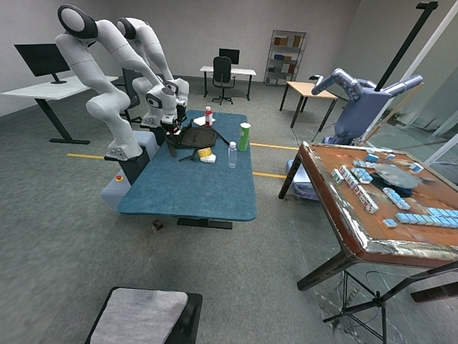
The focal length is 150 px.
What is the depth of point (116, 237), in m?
1.402
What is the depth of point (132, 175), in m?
1.133
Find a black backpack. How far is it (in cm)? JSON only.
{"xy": [195, 140], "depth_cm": 120.6}
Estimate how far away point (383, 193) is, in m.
0.959
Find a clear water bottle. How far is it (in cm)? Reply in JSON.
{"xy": [233, 162], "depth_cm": 101.6}
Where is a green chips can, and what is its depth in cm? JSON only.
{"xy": [245, 132], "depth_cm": 111.2}
